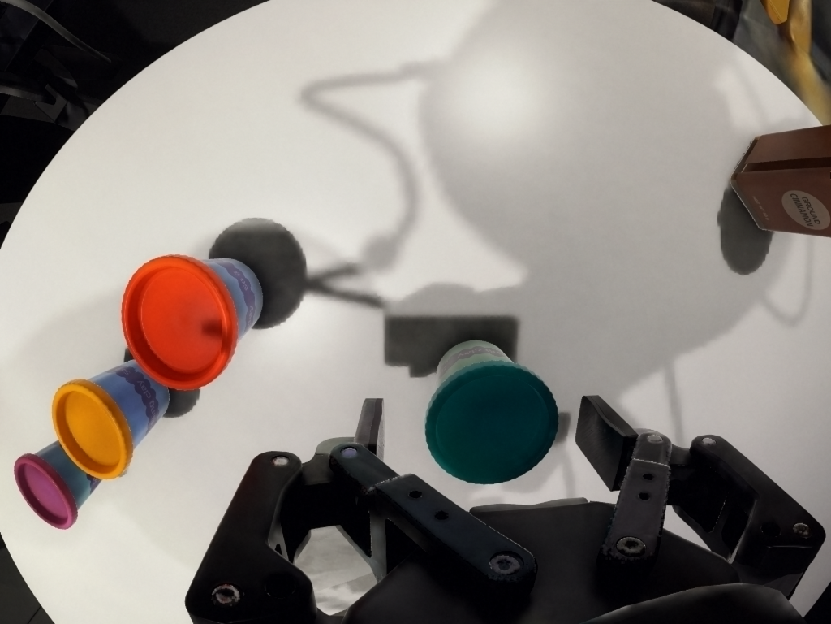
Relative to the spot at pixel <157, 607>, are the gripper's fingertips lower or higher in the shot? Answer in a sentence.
In the shot, the gripper's fingertips appear higher than the spot at pixel <157, 607>.
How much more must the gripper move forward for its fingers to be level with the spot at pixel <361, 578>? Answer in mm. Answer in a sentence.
Only counting the approach direction, the spot at pixel <361, 578> is forward of the fingertip plane by 12mm.
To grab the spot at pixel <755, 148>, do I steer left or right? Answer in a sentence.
To grasp the spot at pixel <755, 148>, the jaws have to slide right.
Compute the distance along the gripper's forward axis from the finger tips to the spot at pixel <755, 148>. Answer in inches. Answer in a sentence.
Measured along the approach axis, the fingertips are short of the spot at pixel <755, 148> by 1.1in.
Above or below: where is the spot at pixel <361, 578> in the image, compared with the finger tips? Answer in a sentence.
The spot at pixel <361, 578> appears below the finger tips in the image.
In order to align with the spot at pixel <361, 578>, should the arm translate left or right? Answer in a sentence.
To reach the spot at pixel <361, 578>, the hand has to go left.
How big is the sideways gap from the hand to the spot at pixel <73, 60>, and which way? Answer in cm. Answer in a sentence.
The side offset from the fingertips to the spot at pixel <73, 60> works out to 28.6cm to the left.
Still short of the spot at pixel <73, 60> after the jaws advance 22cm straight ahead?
No.
